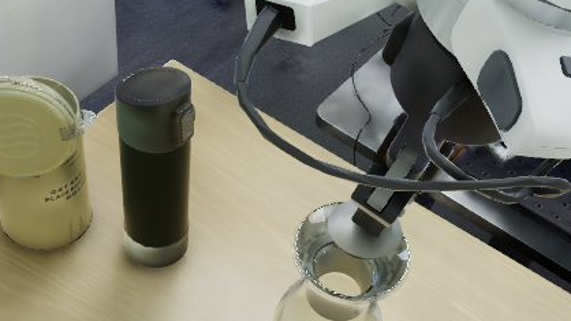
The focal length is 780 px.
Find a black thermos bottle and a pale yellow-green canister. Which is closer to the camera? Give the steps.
Black thermos bottle: at (163, 241), depth ≈ 76.8 cm
Pale yellow-green canister: at (25, 161), depth ≈ 64.0 cm
Depths: 64.0 < 76.8
Answer: pale yellow-green canister
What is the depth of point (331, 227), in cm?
51.9
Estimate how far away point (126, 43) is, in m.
2.097
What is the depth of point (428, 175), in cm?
44.2
